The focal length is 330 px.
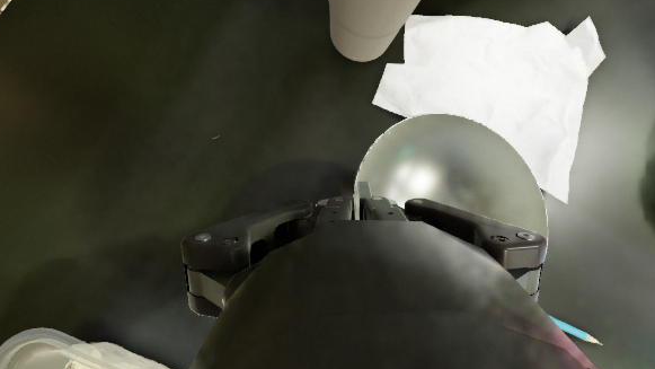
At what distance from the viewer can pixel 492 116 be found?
0.991ft

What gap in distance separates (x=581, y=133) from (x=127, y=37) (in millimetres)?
436

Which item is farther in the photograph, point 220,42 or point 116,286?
point 220,42

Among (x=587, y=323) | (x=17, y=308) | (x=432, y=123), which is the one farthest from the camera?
(x=587, y=323)

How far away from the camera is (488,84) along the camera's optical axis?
12.08 inches

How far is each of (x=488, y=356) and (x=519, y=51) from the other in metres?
0.359

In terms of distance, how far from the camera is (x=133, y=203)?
28.2 cm

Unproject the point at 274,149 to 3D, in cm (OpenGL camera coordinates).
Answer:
(-4.6, 3.1, -29.4)

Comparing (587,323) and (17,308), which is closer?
(17,308)

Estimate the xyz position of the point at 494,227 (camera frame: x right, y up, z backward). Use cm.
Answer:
(6.3, -1.6, -12.1)

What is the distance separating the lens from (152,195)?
283 mm

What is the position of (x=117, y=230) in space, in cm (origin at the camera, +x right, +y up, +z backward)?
(-16.9, -3.7, -27.9)

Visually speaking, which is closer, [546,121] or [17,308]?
[17,308]

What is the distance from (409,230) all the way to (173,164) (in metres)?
0.268

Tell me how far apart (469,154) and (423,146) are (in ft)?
0.107

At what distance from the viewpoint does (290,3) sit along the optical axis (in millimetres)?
307

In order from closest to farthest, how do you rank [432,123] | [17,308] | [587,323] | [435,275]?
[435,275]
[432,123]
[17,308]
[587,323]

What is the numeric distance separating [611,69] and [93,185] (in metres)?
0.504

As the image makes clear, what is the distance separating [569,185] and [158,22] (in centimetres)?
41.3

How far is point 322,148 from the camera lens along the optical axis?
0.297 metres

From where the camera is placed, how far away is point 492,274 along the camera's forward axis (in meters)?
0.060

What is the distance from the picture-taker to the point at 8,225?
10.79 inches

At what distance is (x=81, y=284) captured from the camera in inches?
10.78
